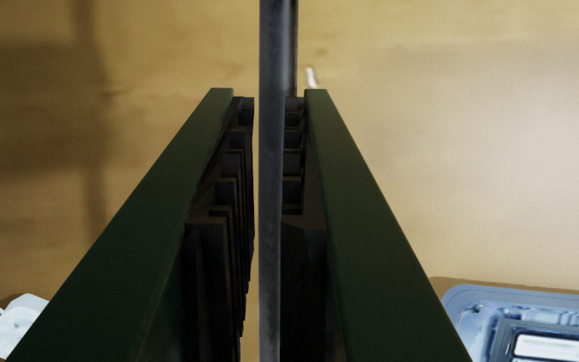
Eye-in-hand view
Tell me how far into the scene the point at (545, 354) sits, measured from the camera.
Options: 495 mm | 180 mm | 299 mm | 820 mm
180 mm
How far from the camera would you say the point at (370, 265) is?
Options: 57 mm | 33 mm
33 mm
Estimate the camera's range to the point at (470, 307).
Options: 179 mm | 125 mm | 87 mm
179 mm
